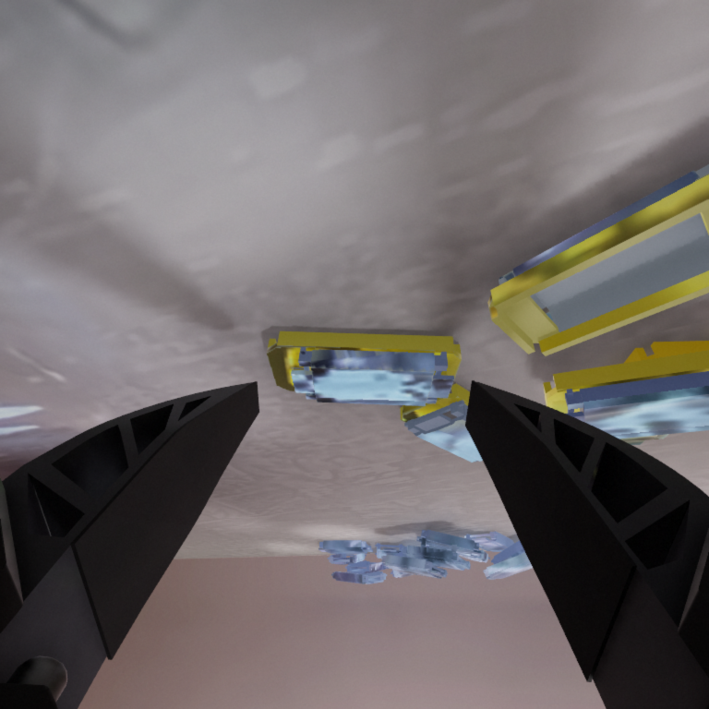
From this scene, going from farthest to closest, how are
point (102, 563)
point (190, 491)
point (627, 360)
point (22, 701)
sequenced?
point (627, 360) → point (190, 491) → point (102, 563) → point (22, 701)

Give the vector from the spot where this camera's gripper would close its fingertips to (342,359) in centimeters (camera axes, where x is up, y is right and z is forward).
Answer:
(1.2, -0.6, 0.2)

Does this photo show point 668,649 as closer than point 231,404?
Yes

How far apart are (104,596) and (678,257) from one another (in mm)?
136

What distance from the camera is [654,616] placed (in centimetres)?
5.2

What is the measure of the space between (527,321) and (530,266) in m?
0.017

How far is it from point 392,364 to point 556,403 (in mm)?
53

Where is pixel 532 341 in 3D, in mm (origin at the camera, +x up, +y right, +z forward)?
(4, 50, 115)

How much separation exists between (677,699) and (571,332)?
0.262 feet

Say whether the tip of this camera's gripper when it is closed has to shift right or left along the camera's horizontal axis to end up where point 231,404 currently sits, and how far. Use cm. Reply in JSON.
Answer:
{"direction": "left", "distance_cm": 3.5}

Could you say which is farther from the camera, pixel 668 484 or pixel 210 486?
pixel 210 486

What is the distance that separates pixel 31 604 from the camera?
2.02 inches

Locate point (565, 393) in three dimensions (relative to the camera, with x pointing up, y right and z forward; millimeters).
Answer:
(-12, 63, 122)

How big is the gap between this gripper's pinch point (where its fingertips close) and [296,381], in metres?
0.024

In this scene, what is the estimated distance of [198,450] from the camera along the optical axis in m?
0.093

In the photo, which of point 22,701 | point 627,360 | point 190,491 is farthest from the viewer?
point 627,360

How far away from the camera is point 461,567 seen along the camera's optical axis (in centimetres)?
30.6

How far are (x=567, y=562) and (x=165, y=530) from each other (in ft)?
0.251

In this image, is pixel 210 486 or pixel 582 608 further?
pixel 210 486

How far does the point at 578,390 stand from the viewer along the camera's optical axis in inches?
4.75

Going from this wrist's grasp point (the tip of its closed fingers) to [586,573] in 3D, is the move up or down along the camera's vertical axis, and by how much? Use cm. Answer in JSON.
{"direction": "down", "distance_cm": 2.2}

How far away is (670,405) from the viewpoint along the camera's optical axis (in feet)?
0.370

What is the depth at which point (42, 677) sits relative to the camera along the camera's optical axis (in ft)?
0.142

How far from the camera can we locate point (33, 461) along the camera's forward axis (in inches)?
2.95

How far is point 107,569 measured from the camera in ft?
0.214

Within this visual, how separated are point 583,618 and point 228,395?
0.089m

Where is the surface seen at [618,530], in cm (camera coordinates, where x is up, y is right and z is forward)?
(-2.7, 4.0, 6.2)
